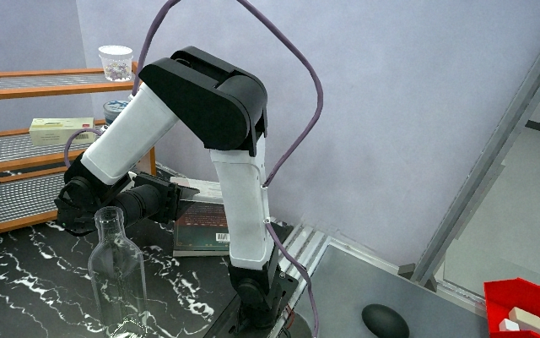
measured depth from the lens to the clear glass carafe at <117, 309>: 429 millimeters.
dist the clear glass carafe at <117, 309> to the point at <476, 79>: 636 millimeters.
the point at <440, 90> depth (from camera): 550 millimeters.
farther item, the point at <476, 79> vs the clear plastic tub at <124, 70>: The clear plastic tub at <124, 70>.
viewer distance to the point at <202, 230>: 709 millimeters.
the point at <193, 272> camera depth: 638 millimeters.
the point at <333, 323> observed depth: 593 millimeters.
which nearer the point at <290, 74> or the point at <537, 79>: The point at <537, 79>.
